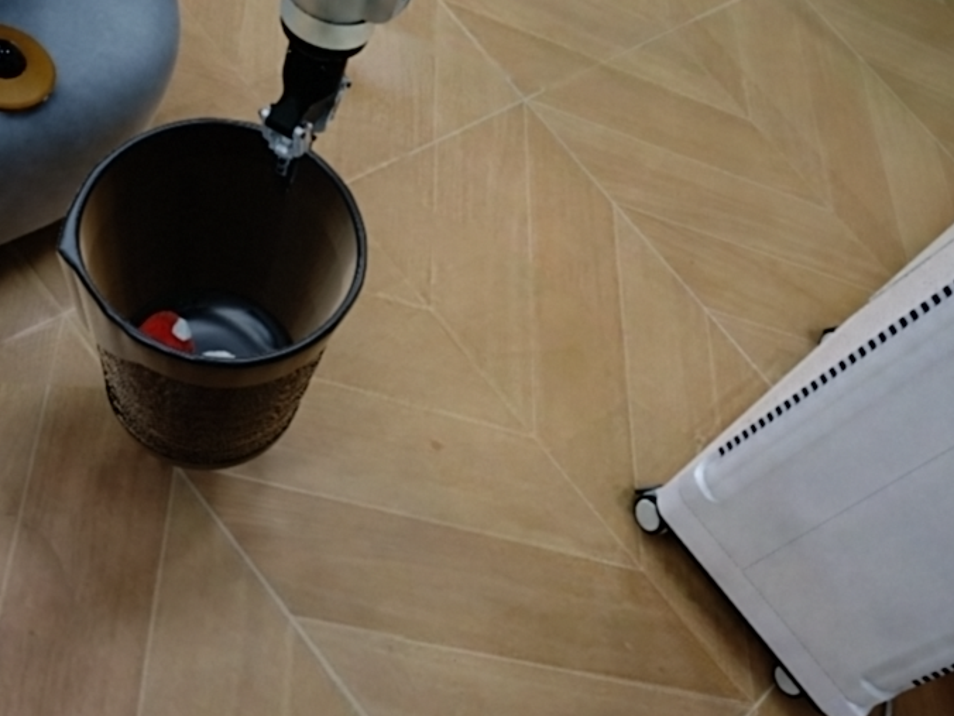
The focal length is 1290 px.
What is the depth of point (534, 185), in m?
1.79
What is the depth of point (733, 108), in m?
2.10
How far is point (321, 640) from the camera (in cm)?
129.3
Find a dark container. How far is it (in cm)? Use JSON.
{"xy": [232, 239], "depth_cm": 121.2}
